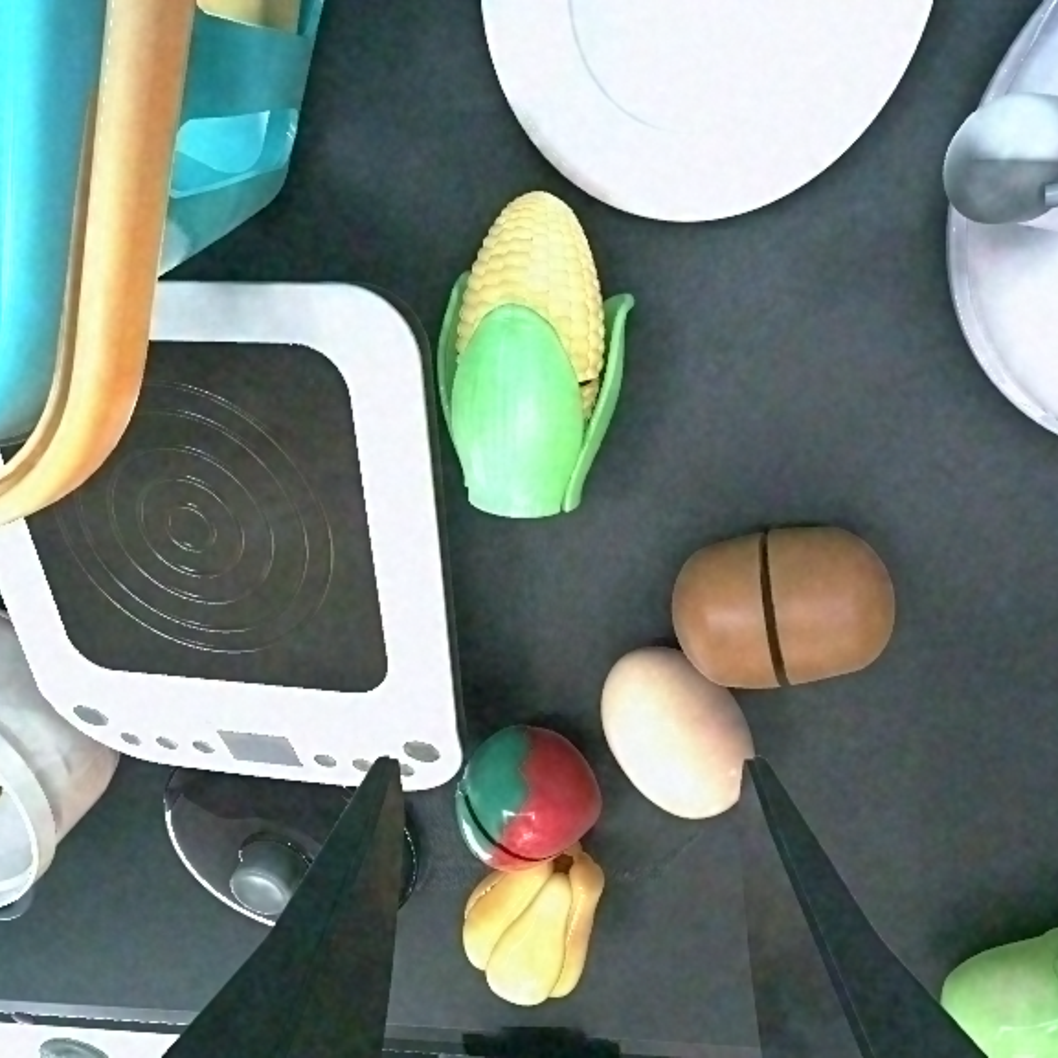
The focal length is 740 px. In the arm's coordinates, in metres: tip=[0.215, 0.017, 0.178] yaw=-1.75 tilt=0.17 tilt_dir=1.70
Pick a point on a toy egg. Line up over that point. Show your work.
Toy egg: at (695, 763)
Where the gripper would land: (640, 454)
Offset right in the image ≈ 0.023 m
Offset up in the image ≈ -0.079 m
Image right, in the arm's axes = (cos(yaw), sin(yaw)) = (cos(-1.75), sin(-1.75)) = (-0.178, -0.984)
Image up, in the arm's axes = (-sin(yaw), cos(yaw)) = (0.984, -0.178)
Move = offset right × image right + offset up × image up = 0.023 × (-0.178, -0.984) + (-0.079) × (0.984, -0.178) = (-0.082, -0.009) m
Goal = tip + move = (0.215, 0.017) + (-0.082, -0.009) = (0.133, 0.008) m
Length of the move = √((-0.082)² + (-0.009)²) = 0.082 m
Lined up already (within 0.02 m)? 0.082 ≥ 0.02, so no
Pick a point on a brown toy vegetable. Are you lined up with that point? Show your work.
Brown toy vegetable: at (720, 581)
Where the gripper would land: (640, 454)
Offset right in the image ≈ 0.025 m
Offset up in the image ≈ -0.023 m
Image right, in the arm's axes = (cos(yaw), sin(yaw)) = (cos(-1.75), sin(-1.75)) = (-0.178, -0.984)
Image up, in the arm's axes = (-sin(yaw), cos(yaw)) = (0.984, -0.178)
Move = offset right × image right + offset up × image up = 0.025 × (-0.178, -0.984) + (-0.023) × (0.984, -0.178) = (-0.027, -0.021) m
Goal = tip + move = (0.215, 0.017) + (-0.027, -0.021) = (0.188, -0.004) m
Length of the move = √((-0.027)² + (-0.021)²) = 0.034 m
Lined up (within 0.02 m)? 0.034 ≥ 0.02, so no
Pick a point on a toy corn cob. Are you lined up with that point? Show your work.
Toy corn cob: at (522, 427)
Where the gripper would land: (640, 454)
Offset right in the image ≈ -0.025 m
Offset up in the image ≈ 0.022 m
Image right, in the arm's axes = (cos(yaw), sin(yaw)) = (cos(-1.75), sin(-1.75)) = (-0.178, -0.984)
Image up, in the arm's axes = (-sin(yaw), cos(yaw)) = (0.984, -0.178)
Move = offset right × image right + offset up × image up = -0.025 × (-0.178, -0.984) + 0.022 × (0.984, -0.178) = (0.026, 0.021) m
Goal = tip + move = (0.215, 0.017) + (0.026, 0.021) = (0.241, 0.038) m
Length of the move = √(0.026² + 0.021²) = 0.033 m
Lined up (within 0.02 m)? 0.033 ≥ 0.02, so no
